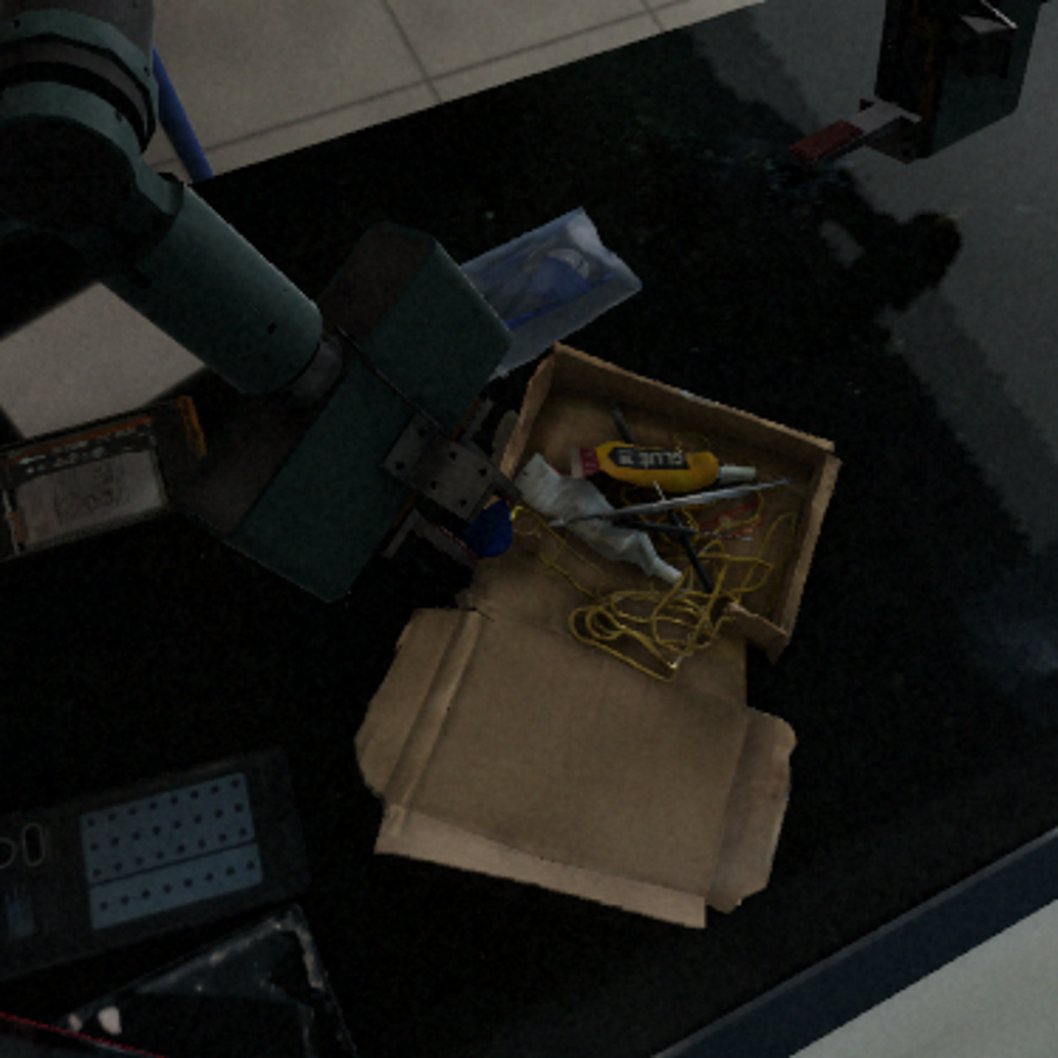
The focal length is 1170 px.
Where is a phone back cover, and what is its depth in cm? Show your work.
Position in the image: (94, 881)
Edge pixels: (110, 786), (151, 938)
Span in the image = sqrt((151 - 110)**2 + (938 - 786)**2) = 157 px
Physical span ~ 7.7 cm
Depth = focal length * physical span / span in the image = 1170 * 7.7 / 157 = 57.4 cm
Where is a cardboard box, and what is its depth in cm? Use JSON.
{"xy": [575, 816], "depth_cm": 57.9}
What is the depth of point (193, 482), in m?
0.493
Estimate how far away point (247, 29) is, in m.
1.854
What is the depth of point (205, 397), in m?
0.690
